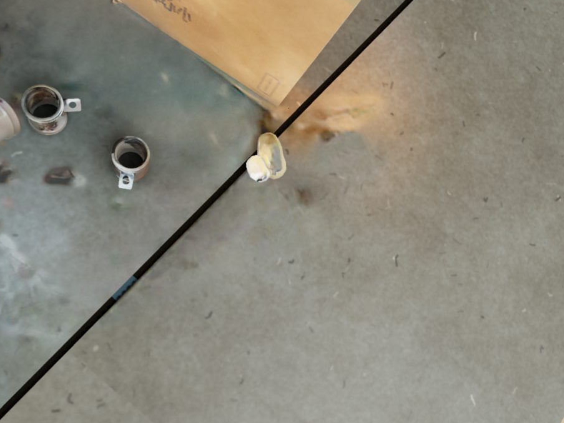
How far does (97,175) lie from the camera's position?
958 millimetres

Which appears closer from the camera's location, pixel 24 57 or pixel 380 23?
pixel 24 57

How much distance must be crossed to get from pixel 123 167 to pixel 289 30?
32.2 centimetres

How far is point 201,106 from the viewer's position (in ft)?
3.344

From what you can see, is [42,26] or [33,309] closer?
[33,309]

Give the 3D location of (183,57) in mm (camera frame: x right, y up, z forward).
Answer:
(-171, 270, 1025)

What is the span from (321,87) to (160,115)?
30.8cm

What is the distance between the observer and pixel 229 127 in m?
1.026

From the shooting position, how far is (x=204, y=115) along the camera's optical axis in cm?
101.8

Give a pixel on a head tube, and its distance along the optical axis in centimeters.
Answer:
(128, 177), 90.9 centimeters

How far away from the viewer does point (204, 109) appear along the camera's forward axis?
1020 millimetres

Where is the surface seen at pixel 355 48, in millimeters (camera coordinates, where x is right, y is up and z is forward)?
(143, 316, 1115)

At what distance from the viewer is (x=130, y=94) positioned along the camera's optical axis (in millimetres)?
993

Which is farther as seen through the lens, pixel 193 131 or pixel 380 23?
pixel 380 23

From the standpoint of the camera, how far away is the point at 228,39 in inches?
36.40

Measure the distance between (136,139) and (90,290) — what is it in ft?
0.814

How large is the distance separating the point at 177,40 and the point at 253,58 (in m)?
0.171

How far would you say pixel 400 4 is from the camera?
3.804 feet
